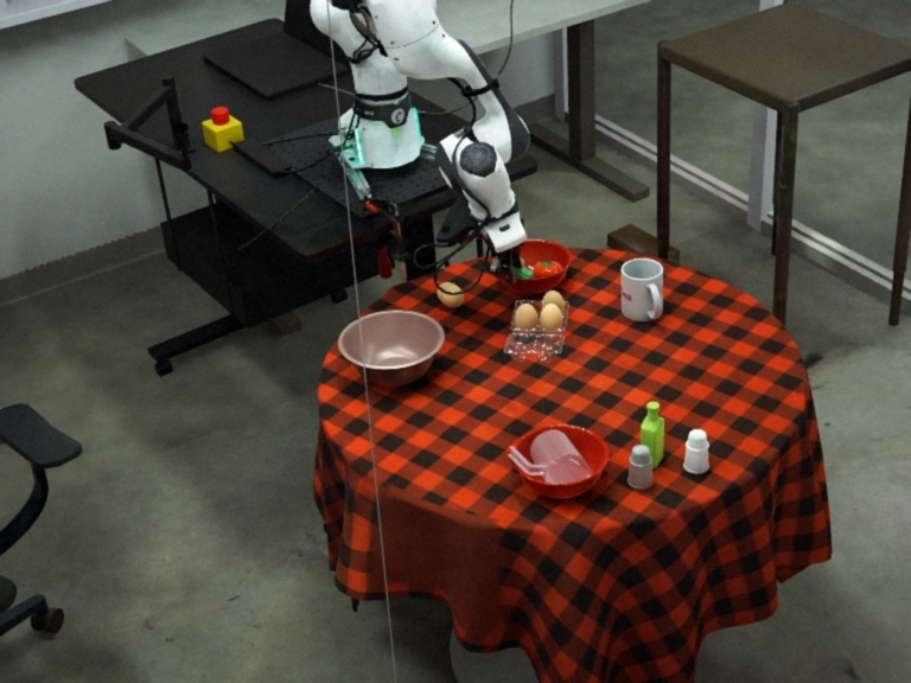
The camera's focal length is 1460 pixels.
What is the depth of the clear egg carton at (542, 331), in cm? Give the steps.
Actual span ~ 10.2 cm
Opposite edges: (511, 327), (563, 334)
Apparent span = sqrt((563 - 511)**2 + (334 - 327)**2) = 52 px
Distance = focal length * actual span / apparent span = 1460 * 10.2 / 52 = 286.4 cm
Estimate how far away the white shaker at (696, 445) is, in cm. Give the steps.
Actual span ~ 8.0 cm
Opposite edges: (696, 429), (696, 474)
Apparent span = 474 - 429 = 45 px
Distance = focal length * actual span / apparent span = 1460 * 8.0 / 45 = 259.6 cm
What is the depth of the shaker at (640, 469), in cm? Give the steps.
Actual span ~ 7.9 cm
Opposite edges: (640, 444), (640, 489)
Apparent span = 489 - 444 = 45 px
Distance = focal length * actual span / apparent span = 1460 * 7.9 / 45 = 256.3 cm
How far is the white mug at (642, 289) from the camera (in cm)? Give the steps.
Actual span ~ 12.6 cm
Opposite edges: (642, 258), (642, 321)
Apparent span = 321 - 258 = 63 px
Distance = focal length * actual span / apparent span = 1460 * 12.6 / 63 = 292.0 cm
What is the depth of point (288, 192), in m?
3.15
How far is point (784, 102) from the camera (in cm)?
349.8
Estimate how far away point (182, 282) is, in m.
4.55
